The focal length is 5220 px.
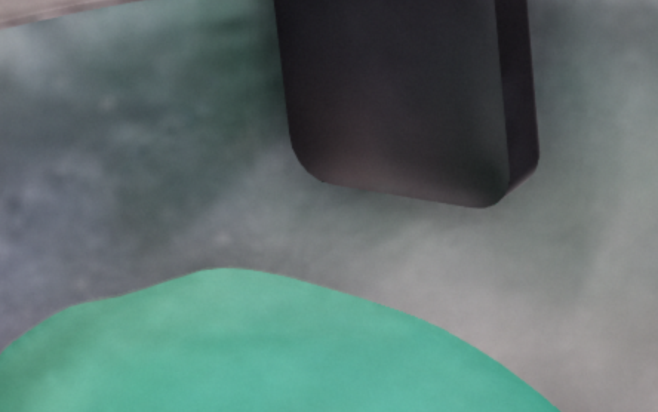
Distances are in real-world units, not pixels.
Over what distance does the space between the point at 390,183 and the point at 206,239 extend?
2.9 cm

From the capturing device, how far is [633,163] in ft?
1.508

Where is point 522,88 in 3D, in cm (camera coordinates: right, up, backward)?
(1.6, 1.0, -43.2)

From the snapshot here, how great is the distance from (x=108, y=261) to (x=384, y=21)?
0.137ft

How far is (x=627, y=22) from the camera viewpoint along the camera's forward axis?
45.6cm

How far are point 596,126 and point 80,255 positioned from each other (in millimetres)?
47

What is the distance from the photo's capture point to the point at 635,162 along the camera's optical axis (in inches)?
18.09

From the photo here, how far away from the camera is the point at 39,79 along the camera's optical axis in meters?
0.456

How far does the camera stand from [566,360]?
462mm

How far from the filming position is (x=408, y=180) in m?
0.438

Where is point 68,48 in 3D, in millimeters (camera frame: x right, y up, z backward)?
(-23, 14, -456)

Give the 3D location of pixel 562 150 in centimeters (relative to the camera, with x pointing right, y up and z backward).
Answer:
(2.1, 0.5, -46.1)

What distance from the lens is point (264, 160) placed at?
463 mm

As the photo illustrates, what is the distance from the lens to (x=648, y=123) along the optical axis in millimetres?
458

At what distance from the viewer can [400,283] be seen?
0.464m
